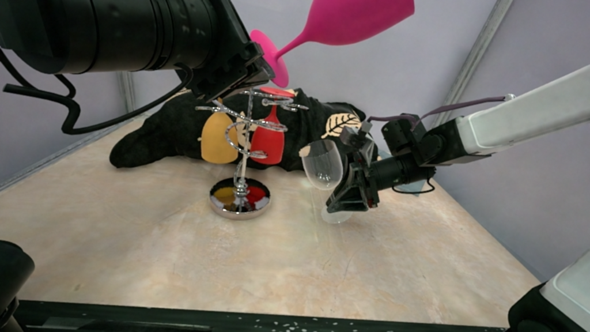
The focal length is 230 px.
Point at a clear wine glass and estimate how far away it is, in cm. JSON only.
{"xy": [322, 155], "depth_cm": 38.5}
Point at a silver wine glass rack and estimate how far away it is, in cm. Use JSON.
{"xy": [227, 198], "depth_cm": 50.0}
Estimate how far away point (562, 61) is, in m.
0.579
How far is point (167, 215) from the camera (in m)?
0.462
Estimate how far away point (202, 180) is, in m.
0.582
